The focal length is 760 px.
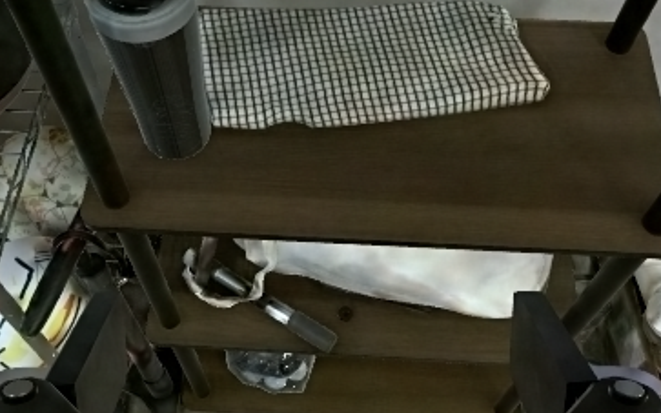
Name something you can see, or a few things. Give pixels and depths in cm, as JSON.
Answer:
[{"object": "checked cloth", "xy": [467, 48], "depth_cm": 84.3}]

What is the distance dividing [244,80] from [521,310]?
0.68 metres

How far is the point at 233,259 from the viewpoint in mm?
1109

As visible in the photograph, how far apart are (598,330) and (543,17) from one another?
72.3cm

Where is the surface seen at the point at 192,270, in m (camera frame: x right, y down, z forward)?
(-0.197, 0.090, 1.079)

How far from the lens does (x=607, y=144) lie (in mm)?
801

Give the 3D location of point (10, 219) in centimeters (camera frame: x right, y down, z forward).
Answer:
(-35.1, 1.3, 82.2)

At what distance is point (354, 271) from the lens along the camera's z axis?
1019 mm

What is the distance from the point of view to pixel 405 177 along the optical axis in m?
0.78

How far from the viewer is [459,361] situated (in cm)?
104.2

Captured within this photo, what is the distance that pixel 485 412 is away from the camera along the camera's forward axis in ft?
4.48

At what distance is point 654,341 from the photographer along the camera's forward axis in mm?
1278

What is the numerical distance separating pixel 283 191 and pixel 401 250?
28.7cm

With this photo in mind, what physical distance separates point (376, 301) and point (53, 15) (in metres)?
0.67

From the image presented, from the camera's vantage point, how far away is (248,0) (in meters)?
1.00
